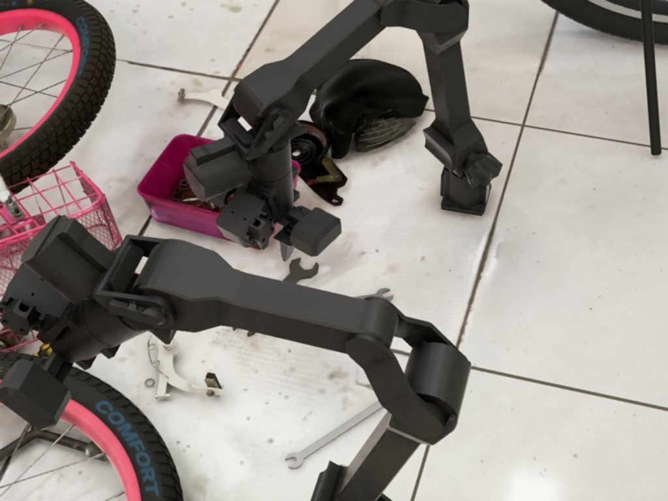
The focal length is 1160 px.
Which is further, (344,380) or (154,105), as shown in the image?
(154,105)

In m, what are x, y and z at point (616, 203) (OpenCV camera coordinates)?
(0.416, -0.070, 1.705)

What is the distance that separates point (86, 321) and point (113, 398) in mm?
339

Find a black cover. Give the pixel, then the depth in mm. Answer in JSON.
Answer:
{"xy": [383, 94], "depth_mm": 1785}

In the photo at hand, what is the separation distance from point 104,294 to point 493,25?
3.947 ft

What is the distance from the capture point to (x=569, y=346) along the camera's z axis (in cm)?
152.2

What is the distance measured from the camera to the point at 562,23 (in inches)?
79.55

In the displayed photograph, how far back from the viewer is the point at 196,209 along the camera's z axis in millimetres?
1633

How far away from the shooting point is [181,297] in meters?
0.99

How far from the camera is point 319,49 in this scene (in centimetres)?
136.2

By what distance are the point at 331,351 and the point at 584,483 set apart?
0.37 metres

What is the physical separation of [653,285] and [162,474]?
2.355 feet

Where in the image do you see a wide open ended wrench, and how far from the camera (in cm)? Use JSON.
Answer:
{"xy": [299, 274], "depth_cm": 162.1}

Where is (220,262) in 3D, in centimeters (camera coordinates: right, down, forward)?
(-10.0, 1.1, 102.4)

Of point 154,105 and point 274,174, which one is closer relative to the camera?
point 274,174

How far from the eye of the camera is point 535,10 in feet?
6.73

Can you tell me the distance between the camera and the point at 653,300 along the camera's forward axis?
157.2cm

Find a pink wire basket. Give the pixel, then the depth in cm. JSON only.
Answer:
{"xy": [25, 226], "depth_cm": 166.1}

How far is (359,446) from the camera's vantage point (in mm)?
1424
